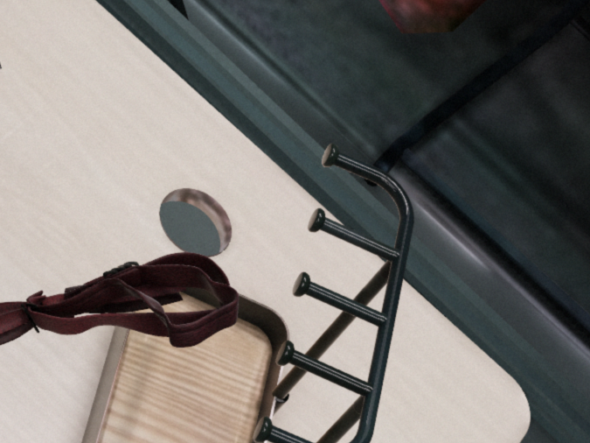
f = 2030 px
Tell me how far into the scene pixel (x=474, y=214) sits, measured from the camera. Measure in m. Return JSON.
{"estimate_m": 2.31}
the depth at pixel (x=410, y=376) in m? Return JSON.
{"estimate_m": 1.29}
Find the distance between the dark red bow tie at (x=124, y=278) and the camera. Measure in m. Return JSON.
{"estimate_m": 0.98}
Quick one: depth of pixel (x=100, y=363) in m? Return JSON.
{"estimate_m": 1.19}
